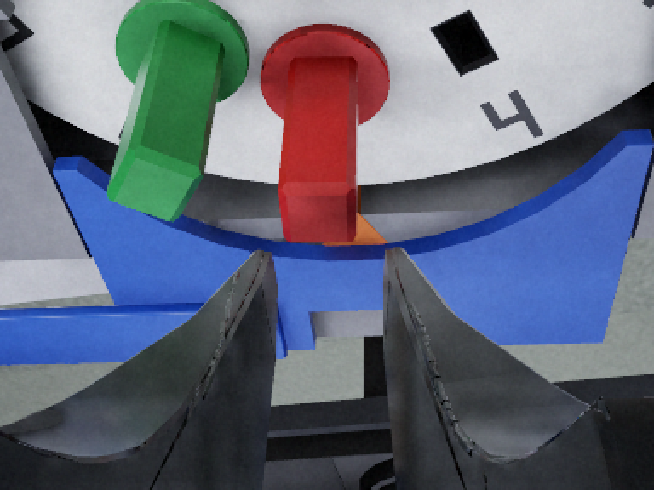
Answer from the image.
i need the depth for the green peg at pixel (191, 62)
[centimeters] Tell me briefly.
Close to 15.8 cm.
Do you think the red peg at pixel (322, 113) or point (561, 317) is closer to the camera? Tell me briefly.
Closer: the red peg at pixel (322, 113)
Compare point (259, 346) with point (617, 21): which one is closer to the camera? Tell me briefly.
Point (259, 346) is closer to the camera.
Judging by depth only, is point (140, 422) nearer to the viewer than point (191, 153)? (Y/N)
Y
is point (242, 354) more distant from the lens than point (58, 278)
(Y/N)
N
What is the distance between the green peg at pixel (191, 62) and the red peg at pixel (322, 113), measured point to point in centimeters? Tell me briefly.
approx 2.5 cm
